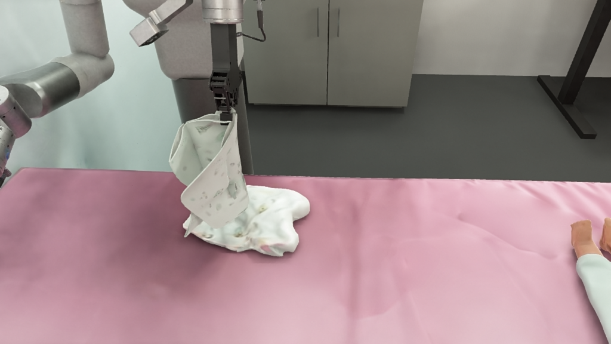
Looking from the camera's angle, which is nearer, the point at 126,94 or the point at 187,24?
the point at 187,24

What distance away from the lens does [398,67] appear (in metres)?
2.23

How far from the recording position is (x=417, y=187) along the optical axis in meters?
0.89

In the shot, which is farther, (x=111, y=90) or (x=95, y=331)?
(x=111, y=90)

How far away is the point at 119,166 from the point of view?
1.40m

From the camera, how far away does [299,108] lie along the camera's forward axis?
8.078 ft

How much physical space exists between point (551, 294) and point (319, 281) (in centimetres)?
37.4

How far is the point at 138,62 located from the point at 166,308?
3.511 ft

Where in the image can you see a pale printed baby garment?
(216, 203)

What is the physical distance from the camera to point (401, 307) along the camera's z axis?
66.9 cm

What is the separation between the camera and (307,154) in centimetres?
211.7

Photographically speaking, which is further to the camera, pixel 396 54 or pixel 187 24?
pixel 396 54

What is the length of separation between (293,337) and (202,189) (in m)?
0.26

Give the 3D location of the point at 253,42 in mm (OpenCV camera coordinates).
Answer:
(-269, -670, 2191)

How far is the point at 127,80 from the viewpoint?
1410 millimetres

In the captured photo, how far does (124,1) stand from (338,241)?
24.99 inches

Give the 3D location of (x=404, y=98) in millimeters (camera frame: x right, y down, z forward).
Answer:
(545, -403, 2342)

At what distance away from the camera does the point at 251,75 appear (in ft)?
7.59
